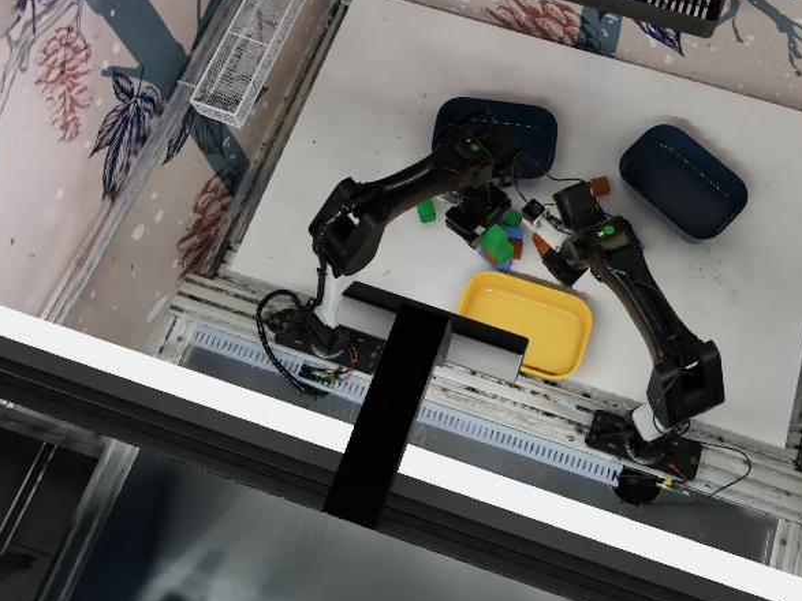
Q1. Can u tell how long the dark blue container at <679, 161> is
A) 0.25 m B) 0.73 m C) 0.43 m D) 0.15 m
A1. A

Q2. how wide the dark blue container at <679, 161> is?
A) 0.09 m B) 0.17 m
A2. B

